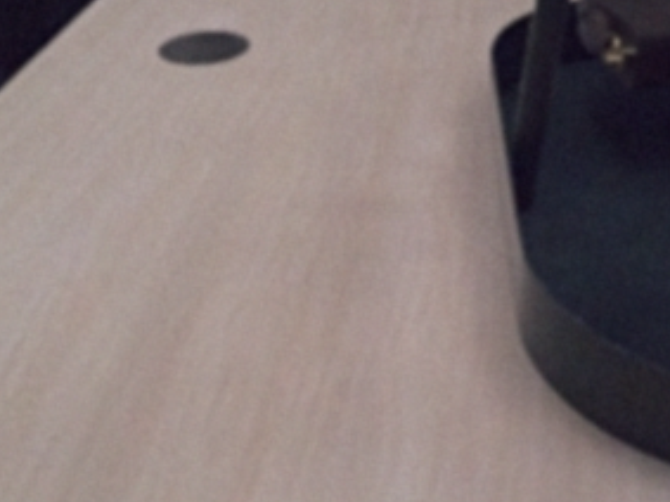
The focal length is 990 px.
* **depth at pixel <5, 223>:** 0.391 meters
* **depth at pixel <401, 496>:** 0.259 meters
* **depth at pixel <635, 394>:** 0.257 meters
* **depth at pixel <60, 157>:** 0.437 meters
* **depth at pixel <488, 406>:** 0.288 meters
